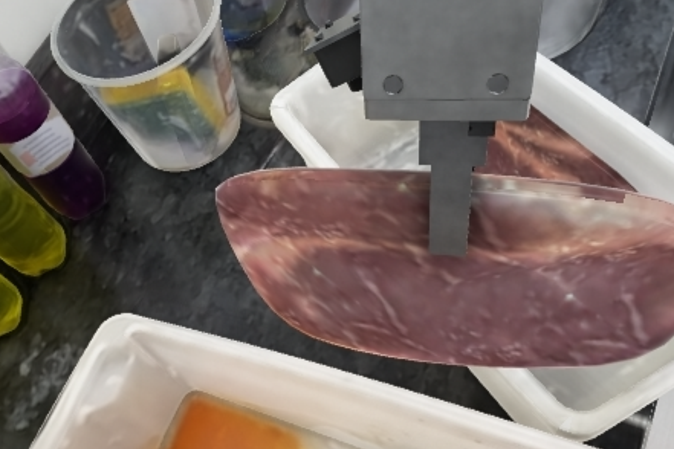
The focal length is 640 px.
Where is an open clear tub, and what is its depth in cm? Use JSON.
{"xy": [170, 100], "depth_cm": 54.2}
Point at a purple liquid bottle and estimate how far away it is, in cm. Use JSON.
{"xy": [28, 145], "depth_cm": 53.6}
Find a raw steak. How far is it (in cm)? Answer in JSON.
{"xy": [549, 277], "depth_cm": 26.8}
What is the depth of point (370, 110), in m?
0.180
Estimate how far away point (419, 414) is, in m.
0.359
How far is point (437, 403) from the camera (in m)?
0.355
